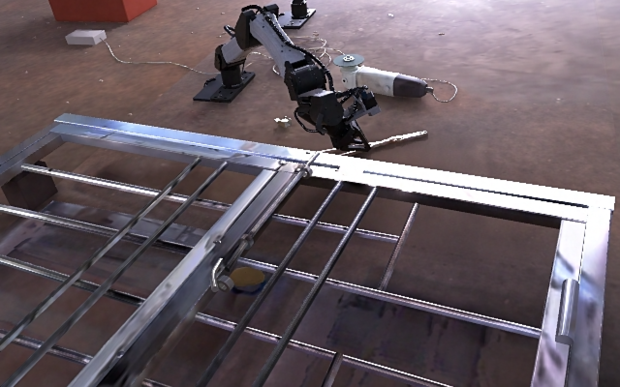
Which of the silver metal window grille at <567, 324> and the white angle grinder at <412, 90> is at the greater distance from the camera? Tell me briefly.
=> That's the white angle grinder.
Which of point <225, 148> and point <77, 326> is at the greater distance from the camera? Tell me briefly.
=> That's point <225, 148>.
Which of point <619, 111> and point <602, 192> is at the greater distance from the camera? Tell me briefly.
=> That's point <619, 111>.
Which of point <618, 123> and point <345, 218> is at the greater distance from the camera? Tell me briefly.
=> That's point <618, 123>.
At what distance from the camera does point <124, 206> appear? Tell me briefly.
=> It's about 1.32 m away.
So how far is the white angle grinder at <412, 90> from the silver metal window grille at <567, 324>? Tell me briefly.
=> It comes to 0.97 m.
